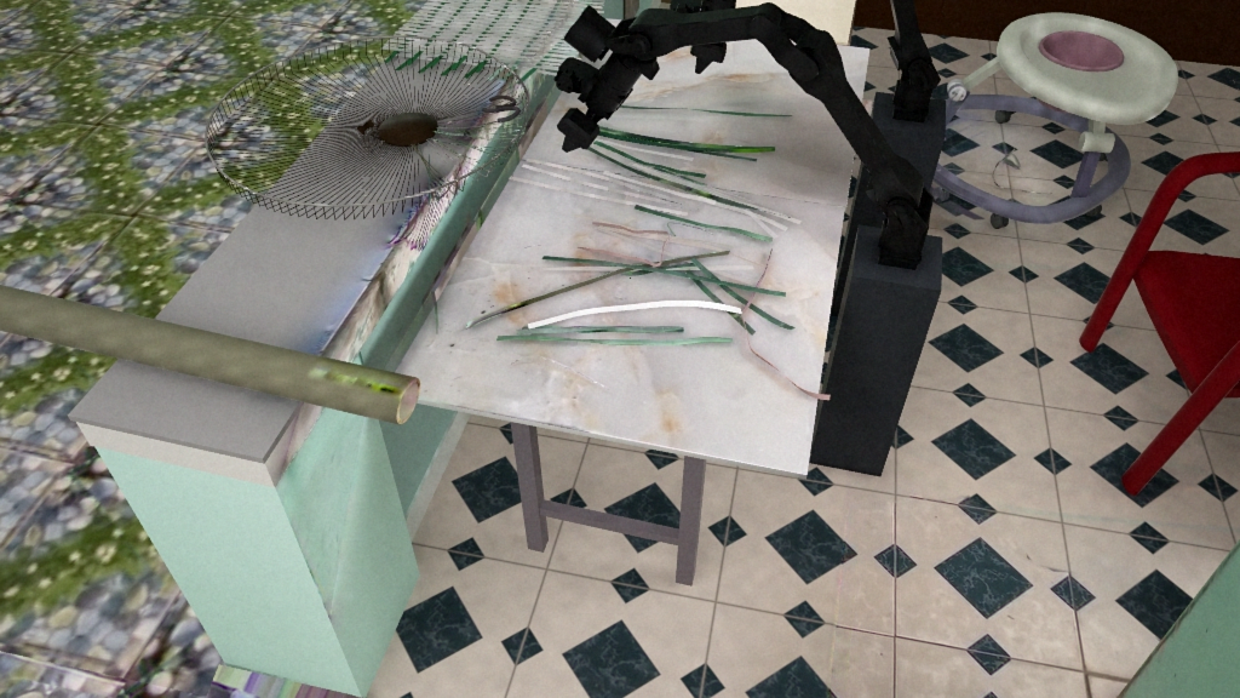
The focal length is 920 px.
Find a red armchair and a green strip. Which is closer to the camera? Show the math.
Red armchair: at (1188, 319), depth ≈ 176.4 cm
Green strip: at (532, 337), depth ≈ 136.5 cm
Comparison: 136.5 < 176.4
Closer: green strip
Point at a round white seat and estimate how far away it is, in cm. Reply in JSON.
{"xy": [1039, 56], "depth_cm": 233.8}
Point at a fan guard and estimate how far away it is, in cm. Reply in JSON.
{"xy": [395, 125], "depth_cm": 155.7}
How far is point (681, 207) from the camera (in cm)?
160.5
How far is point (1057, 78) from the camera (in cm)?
226.0
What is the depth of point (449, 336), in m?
1.39
